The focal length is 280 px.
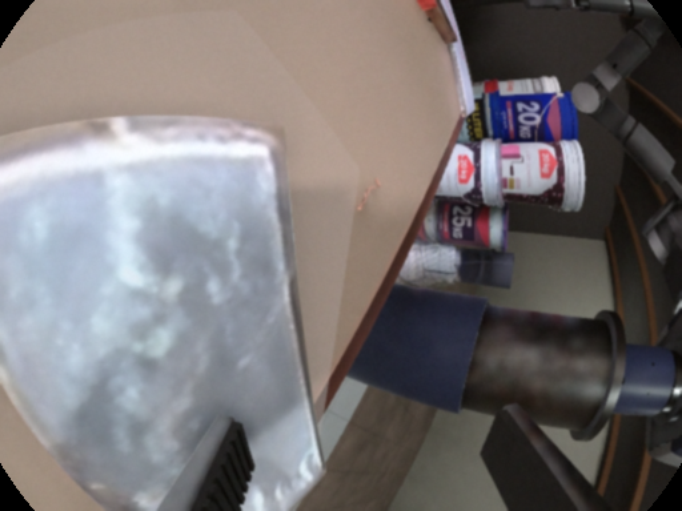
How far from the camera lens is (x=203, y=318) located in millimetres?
61

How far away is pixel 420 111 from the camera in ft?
0.567

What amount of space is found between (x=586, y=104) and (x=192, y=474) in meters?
0.737

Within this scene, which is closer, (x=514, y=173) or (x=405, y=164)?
(x=405, y=164)

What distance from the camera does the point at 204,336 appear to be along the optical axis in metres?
0.061

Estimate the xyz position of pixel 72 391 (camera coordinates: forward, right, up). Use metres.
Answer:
(0.032, -0.055, -0.028)

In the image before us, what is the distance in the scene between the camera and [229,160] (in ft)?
0.209

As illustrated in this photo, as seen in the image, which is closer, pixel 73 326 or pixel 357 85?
pixel 73 326

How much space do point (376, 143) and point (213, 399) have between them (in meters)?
0.127

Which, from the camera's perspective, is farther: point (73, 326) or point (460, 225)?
point (460, 225)

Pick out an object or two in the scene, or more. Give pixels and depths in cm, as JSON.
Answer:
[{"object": "dark brown rods", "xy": [445, 29], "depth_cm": 20.6}]

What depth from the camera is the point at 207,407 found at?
0.061 metres

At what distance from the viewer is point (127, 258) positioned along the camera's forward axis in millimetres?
45

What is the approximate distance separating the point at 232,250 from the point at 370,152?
8.6 centimetres

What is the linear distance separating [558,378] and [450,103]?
12.93 inches

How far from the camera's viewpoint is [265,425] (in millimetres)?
80

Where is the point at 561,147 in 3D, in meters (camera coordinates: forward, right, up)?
(0.813, 0.906, 0.446)

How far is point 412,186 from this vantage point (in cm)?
16.7
